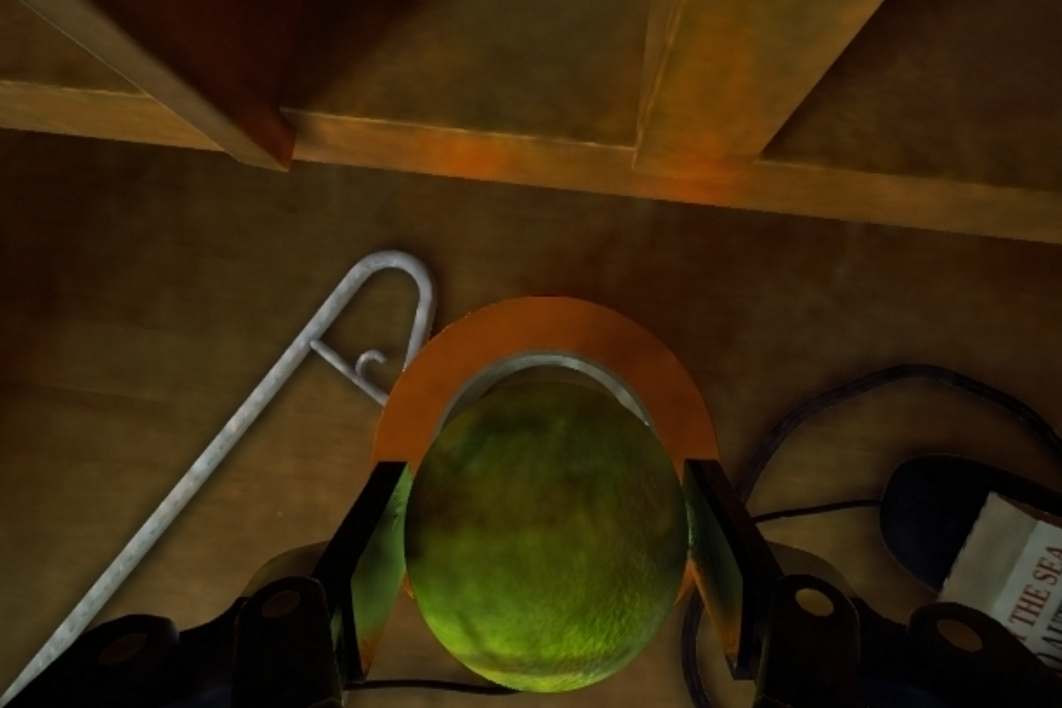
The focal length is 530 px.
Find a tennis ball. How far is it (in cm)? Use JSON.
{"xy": [573, 573], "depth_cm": 8.9}
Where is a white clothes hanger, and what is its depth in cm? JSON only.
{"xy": [75, 629], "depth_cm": 20.8}
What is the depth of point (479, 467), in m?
0.098
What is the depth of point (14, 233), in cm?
24.8
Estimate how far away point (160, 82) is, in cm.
6.4
